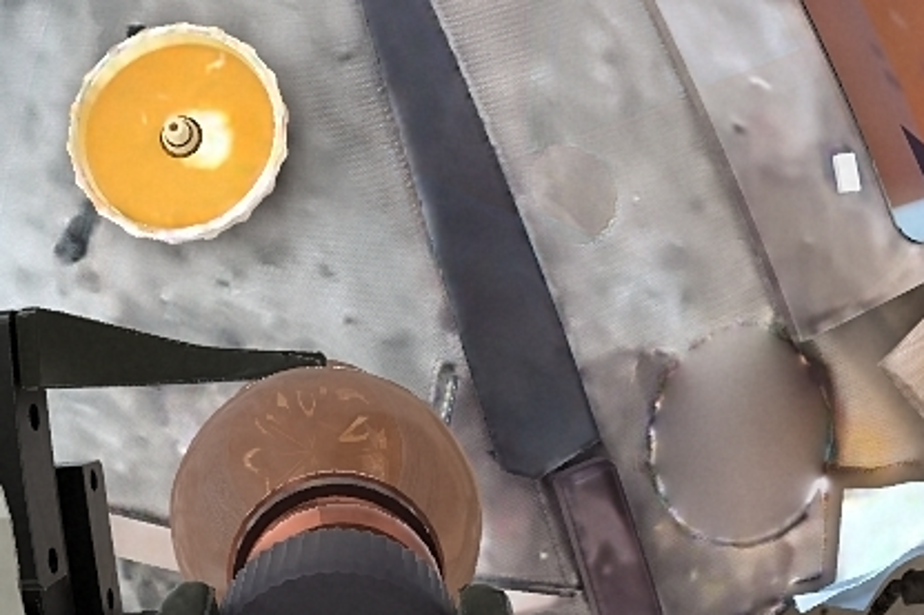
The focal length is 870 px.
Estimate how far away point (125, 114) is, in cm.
39.7
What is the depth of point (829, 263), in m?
0.383
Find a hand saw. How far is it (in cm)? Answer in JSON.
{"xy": [494, 260], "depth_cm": 38.6}
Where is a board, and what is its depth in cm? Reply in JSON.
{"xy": [802, 216], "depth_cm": 38.7}
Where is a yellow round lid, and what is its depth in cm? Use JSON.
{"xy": [172, 163], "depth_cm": 39.5}
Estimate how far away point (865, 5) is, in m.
0.347
